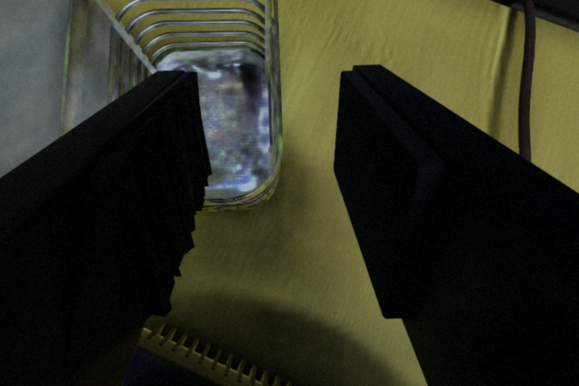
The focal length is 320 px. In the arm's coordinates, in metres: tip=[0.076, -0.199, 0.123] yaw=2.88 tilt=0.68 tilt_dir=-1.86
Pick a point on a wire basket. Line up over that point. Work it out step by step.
Wire basket: at (247, 105)
Going straight down, the gripper lands at: (270, 152)
Error right in the picture ≈ -0.014 m
Error up in the picture ≈ 0.051 m
Picture right, in the arm's axes = (cos(yaw), sin(yaw)) = (cos(2.88), sin(2.88)) = (-0.966, 0.259)
Picture up, in the arm's axes = (-sin(yaw), cos(yaw)) = (-0.259, -0.966)
Move = error right * picture right + error up * picture up = -0.014 * (-0.966, 0.259) + 0.051 * (-0.259, -0.966) = (0.000, -0.053) m
New position = tip + move = (0.076, -0.199) + (0.000, -0.053) = (0.076, -0.252) m
Length of the move = sqrt(0.000^2 + (-0.053)^2) = 0.053 m
Lined up before moving (within 0.02 m)? 0.053 >= 0.02, so no
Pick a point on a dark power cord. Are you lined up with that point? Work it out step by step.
Dark power cord: at (527, 79)
Going straight down, the gripper lands at: (270, 152)
Error right in the picture ≈ 0.164 m
Error up in the picture ≈ 0.059 m
Picture right, in the arm's axes = (cos(yaw), sin(yaw)) = (cos(2.88), sin(2.88)) = (-0.966, 0.259)
Picture up, in the arm's axes = (-sin(yaw), cos(yaw)) = (-0.259, -0.966)
Move = error right * picture right + error up * picture up = 0.164 * (-0.966, 0.259) + 0.059 * (-0.259, -0.966) = (-0.174, -0.015) m
New position = tip + move = (0.076, -0.199) + (-0.174, -0.015) = (-0.098, -0.214) m
Length of the move = sqrt((-0.174)^2 + (-0.015)^2) = 0.175 m
Lined up (within 0.02 m)? 0.175 >= 0.02, so no
